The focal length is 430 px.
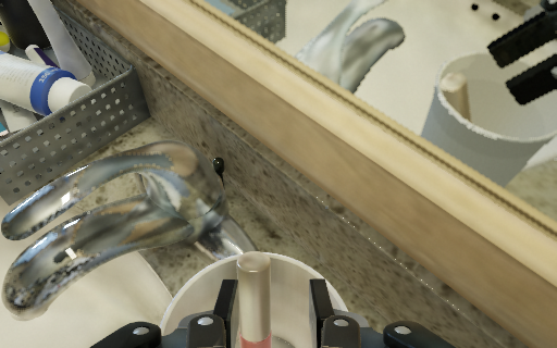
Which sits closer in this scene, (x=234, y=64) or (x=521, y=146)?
(x=521, y=146)

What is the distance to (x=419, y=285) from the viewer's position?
9.89 inches

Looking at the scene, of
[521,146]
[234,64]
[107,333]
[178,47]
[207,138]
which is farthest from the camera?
[107,333]

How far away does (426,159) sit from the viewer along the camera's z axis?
22.1 cm

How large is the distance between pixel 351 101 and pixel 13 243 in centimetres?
38.1

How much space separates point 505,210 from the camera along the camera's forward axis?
7.86 inches

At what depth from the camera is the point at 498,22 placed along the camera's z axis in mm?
156

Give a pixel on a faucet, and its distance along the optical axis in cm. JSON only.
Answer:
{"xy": [176, 170], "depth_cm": 27.3}

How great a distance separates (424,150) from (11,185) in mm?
328

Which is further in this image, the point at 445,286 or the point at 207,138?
the point at 207,138

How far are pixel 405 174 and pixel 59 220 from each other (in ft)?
1.077

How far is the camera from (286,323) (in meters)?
0.274

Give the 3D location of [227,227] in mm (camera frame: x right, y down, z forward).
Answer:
(-39, 42, 331)

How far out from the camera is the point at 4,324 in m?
0.443

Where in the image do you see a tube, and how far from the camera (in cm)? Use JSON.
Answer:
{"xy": [70, 61], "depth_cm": 41.7}

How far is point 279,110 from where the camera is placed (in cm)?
26.5

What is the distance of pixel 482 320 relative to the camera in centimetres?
23.5

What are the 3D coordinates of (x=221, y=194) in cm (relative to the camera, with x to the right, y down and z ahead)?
(-4.3, 1.5, 32.3)

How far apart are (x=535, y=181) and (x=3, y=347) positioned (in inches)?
19.45
